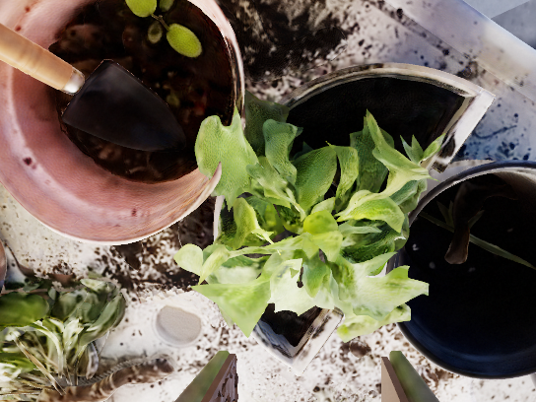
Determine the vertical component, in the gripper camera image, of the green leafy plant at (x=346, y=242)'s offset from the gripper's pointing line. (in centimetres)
up 3.7
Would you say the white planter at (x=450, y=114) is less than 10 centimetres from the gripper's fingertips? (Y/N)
N
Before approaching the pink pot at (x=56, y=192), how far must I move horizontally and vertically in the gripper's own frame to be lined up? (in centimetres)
left 14.9 and up 6.6
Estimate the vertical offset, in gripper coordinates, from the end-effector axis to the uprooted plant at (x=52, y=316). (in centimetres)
down 3.4
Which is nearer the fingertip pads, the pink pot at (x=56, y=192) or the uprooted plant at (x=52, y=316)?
pink pot
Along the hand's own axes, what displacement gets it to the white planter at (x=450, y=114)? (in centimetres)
right 8.1, up 11.2 and forward 14.0
